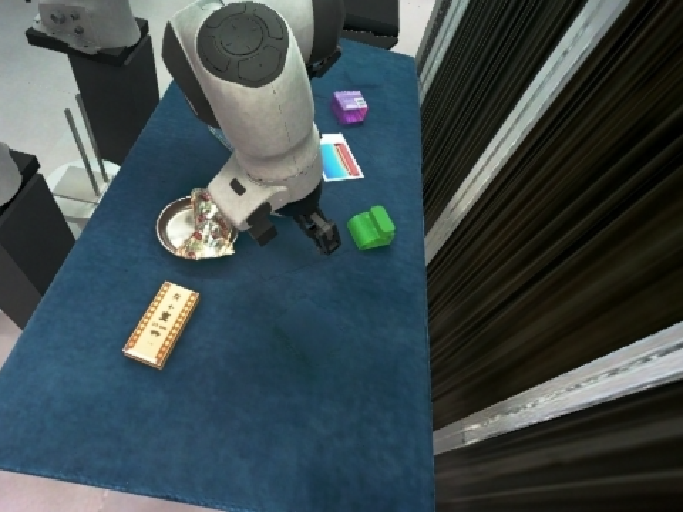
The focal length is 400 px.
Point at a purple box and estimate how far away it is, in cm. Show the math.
Position in the image: (355, 111)
Opposite edges: (330, 107), (368, 107)
Span in pixels = 368 - 330 = 38 px
Actual span ≈ 9.0 cm
Distance from the camera = focal length * actual span / span in pixels = 400 * 9.0 / 38 = 94.7 cm
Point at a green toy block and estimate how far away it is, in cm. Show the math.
Position in the image: (363, 231)
Opposite edges: (354, 238), (391, 220)
Span in pixels = sqrt((391 - 354)^2 + (238 - 220)^2) = 41 px
Actual span ≈ 7.5 cm
Distance from the camera = focal length * actual span / span in pixels = 400 * 7.5 / 41 = 73.2 cm
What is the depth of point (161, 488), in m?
0.483
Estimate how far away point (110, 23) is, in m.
0.863
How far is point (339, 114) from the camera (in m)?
0.921
